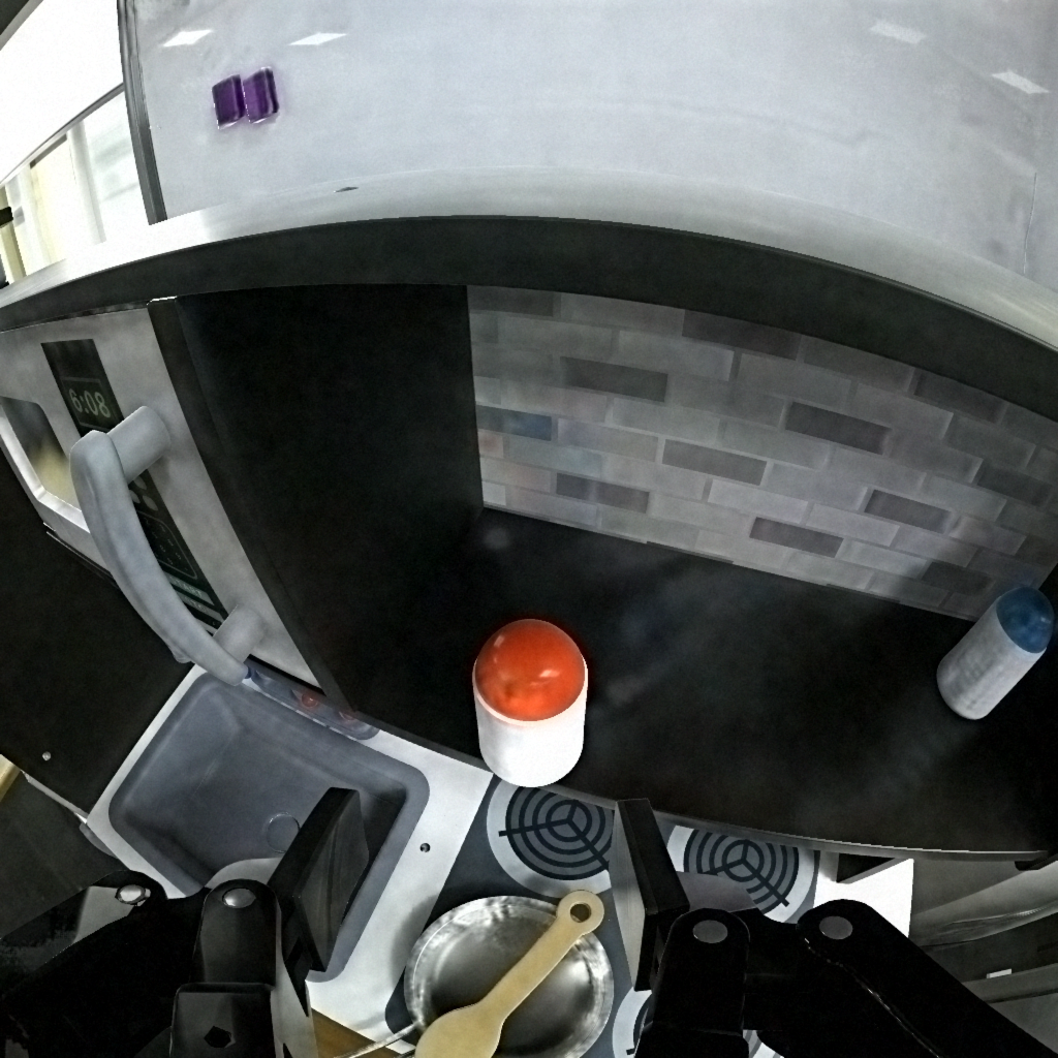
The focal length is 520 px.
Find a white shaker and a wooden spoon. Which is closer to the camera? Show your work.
White shaker: pixel (524, 750), depth ≈ 13.5 cm
Wooden spoon: pixel (477, 1033), depth ≈ 19.1 cm
Depths: 13.5 < 19.1
Closer: white shaker
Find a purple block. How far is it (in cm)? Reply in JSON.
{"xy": [230, 99], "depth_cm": 33.4}
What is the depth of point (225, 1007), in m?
0.03
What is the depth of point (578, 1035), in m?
0.20
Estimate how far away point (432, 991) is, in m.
0.23
